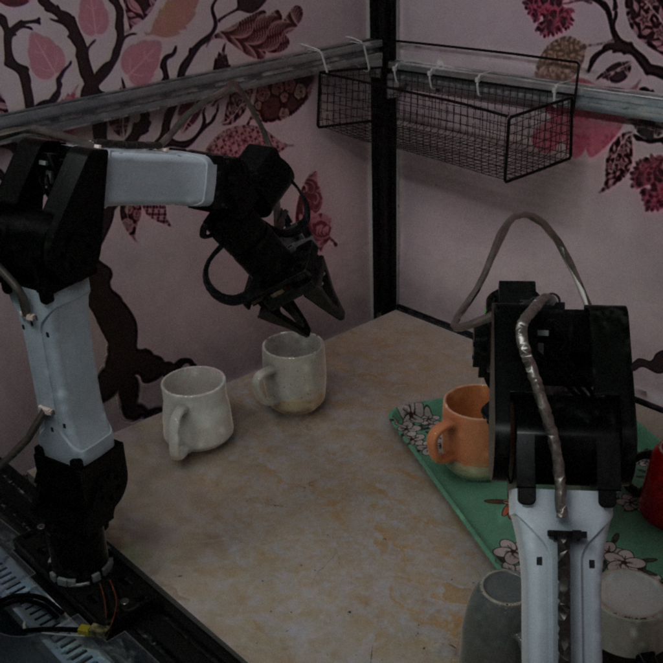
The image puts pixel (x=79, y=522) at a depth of ninety-seven centimetres.
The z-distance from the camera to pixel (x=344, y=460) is one hundred twenty-two centimetres.
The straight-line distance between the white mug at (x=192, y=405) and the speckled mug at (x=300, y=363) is sixteen centimetres.
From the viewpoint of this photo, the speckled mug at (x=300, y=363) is one hundred twenty-eight centimetres away.
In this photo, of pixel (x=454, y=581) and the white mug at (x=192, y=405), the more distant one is the white mug at (x=192, y=405).
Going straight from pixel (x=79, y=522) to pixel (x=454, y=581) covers forty centimetres.
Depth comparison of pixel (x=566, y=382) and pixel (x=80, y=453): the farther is pixel (x=80, y=453).
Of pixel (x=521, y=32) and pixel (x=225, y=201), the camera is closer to pixel (x=225, y=201).
